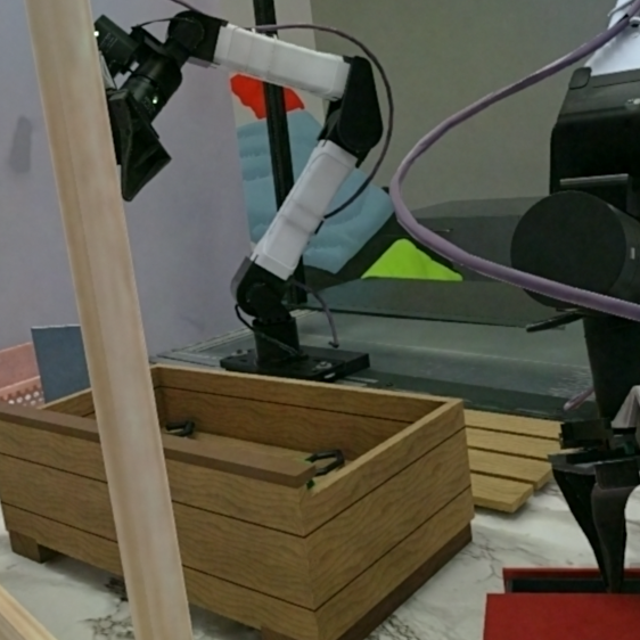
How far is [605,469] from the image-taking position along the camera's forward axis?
15.74 inches

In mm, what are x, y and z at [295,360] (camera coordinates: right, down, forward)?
(-33, 55, 1127)

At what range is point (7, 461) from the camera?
700mm

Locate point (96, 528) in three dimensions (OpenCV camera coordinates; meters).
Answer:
(-0.169, 0.157, 0.633)

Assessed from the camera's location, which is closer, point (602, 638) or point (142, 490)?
point (142, 490)

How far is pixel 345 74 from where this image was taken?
108.3 cm

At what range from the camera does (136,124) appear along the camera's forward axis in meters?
0.958

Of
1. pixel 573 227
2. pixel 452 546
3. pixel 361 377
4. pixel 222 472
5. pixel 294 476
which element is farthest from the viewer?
pixel 361 377

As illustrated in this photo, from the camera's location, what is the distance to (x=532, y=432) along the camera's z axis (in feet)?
2.633

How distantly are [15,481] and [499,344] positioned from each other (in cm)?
72.6

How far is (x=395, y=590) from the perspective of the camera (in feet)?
1.854

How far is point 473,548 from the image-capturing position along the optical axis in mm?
634

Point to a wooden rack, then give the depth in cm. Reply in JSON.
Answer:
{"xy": [113, 345], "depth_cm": 32.6}

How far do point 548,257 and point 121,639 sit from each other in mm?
400

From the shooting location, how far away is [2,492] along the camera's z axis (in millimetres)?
719

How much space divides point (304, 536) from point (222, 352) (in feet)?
2.962

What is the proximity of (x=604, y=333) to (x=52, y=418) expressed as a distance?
0.423 metres

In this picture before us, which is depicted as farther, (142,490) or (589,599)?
(589,599)
